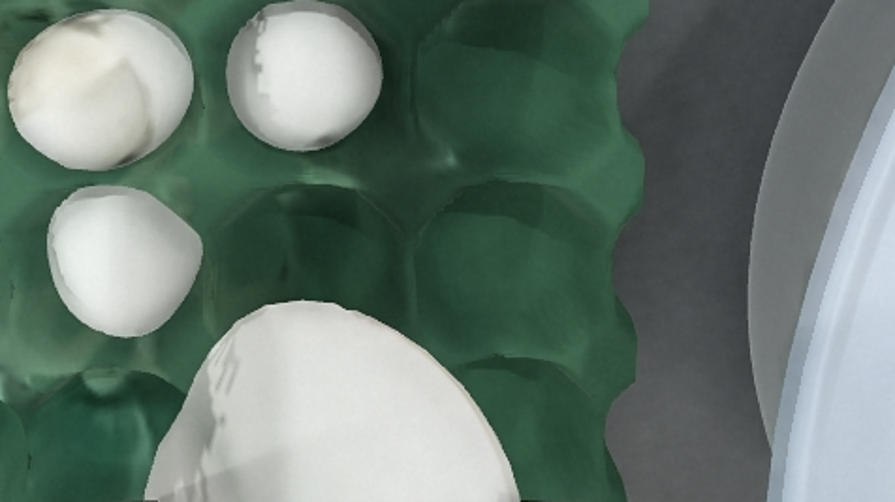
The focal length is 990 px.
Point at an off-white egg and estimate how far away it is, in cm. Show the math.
Position in the image: (61, 85)
Opposite edges: (44, 30), (159, 145)
Apparent size = sqrt((159 - 44)**2 + (145 - 30)**2) = 163 px
Real size ~ 4.1 cm
Depth = focal length * real size / apparent size = 990 * 4.1 / 163 = 24.9 cm
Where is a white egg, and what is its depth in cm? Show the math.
Position in the image: (305, 83)
Opposite edges: (225, 75), (383, 75)
Apparent size = 383 - 225 = 158 px
Real size ~ 4.2 cm
Depth = focal length * real size / apparent size = 990 * 4.2 / 158 = 26.3 cm
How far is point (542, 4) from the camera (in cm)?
25.8
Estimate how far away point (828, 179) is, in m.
0.218
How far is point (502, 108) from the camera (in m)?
0.282
